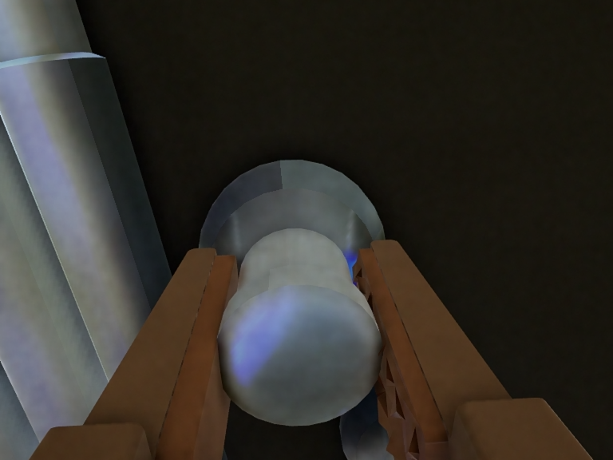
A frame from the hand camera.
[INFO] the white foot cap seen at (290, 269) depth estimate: 4.8 cm
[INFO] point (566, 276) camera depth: 9.5 cm
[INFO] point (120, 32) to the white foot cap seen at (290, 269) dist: 5.7 cm
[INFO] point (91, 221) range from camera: 6.8 cm
